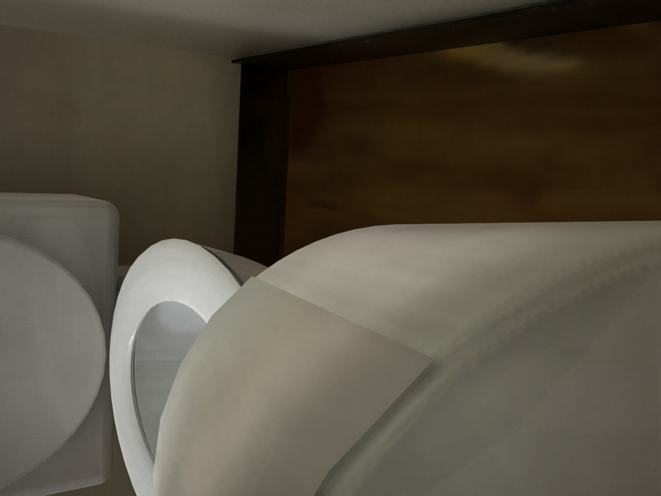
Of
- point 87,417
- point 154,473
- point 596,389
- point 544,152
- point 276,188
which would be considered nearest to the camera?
point 596,389

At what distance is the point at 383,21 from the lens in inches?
36.56

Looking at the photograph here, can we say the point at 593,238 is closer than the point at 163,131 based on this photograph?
Yes

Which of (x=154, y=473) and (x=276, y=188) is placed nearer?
(x=154, y=473)

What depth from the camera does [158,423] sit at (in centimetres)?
97.8

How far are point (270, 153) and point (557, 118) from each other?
63.4 centimetres

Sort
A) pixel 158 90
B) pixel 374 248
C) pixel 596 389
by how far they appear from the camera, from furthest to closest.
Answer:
pixel 158 90
pixel 374 248
pixel 596 389

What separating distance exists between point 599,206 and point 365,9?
0.355 meters

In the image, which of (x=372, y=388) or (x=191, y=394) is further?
(x=191, y=394)

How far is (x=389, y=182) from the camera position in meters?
1.155

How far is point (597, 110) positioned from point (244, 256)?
0.737 meters

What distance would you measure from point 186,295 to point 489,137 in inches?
18.01

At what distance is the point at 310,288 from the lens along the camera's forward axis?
11.1cm

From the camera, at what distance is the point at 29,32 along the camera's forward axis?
3.711 ft

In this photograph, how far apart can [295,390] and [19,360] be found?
0.973 m

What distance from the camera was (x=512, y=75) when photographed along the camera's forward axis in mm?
948

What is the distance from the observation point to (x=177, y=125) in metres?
1.287

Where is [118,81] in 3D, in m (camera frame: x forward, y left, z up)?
(1.218, 0.351, 0.275)

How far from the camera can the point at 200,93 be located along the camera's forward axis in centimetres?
130.3

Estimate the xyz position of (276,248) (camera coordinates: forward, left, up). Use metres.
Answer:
(1.425, 0.105, -0.001)

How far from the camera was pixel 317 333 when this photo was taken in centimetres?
8.7

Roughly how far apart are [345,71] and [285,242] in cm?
35.0

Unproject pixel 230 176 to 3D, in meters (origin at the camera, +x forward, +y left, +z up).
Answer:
(1.357, 0.185, 0.131)
